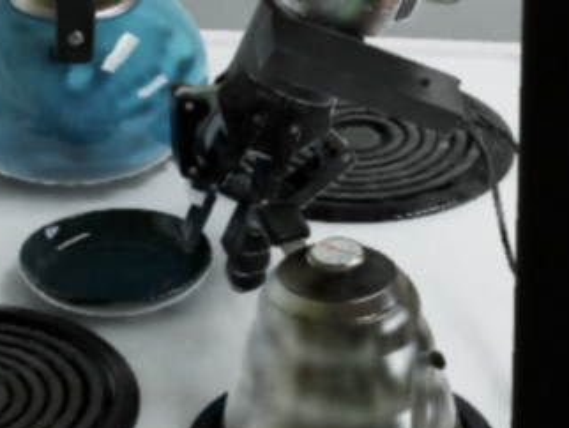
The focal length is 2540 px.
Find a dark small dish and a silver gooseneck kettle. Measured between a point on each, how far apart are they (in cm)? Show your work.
Dark small dish: at (87, 264), depth ≈ 174.2 cm
Silver gooseneck kettle: at (382, 382), depth ≈ 148.3 cm
Difference in the image plane ≈ 21.3 cm
Depth difference = 174.2 - 148.3 = 25.9 cm
Distance = √(difference in the image plane² + depth difference²) = √(21.3² + 25.9²) = 33.5 cm
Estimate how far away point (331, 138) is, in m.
1.705
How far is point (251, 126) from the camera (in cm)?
167.1
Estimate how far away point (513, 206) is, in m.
1.830
